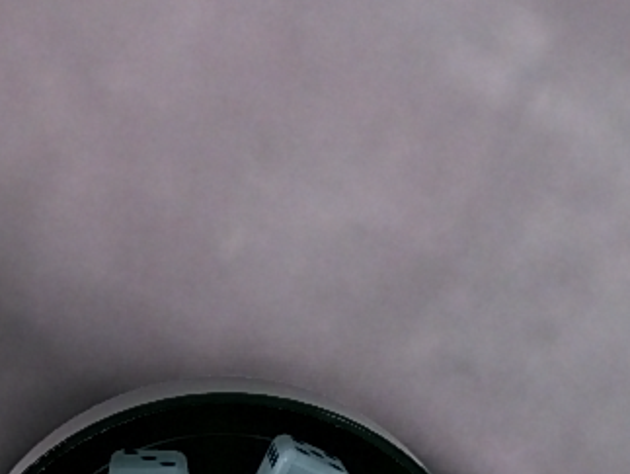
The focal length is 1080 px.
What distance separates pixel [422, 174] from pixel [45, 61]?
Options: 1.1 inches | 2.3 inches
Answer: 2.3 inches
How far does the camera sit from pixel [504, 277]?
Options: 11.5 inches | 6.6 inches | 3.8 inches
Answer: 6.6 inches
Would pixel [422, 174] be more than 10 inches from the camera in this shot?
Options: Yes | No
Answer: No
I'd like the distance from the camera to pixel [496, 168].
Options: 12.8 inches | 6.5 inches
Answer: 6.5 inches
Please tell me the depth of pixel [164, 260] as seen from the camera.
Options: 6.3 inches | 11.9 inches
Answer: 6.3 inches
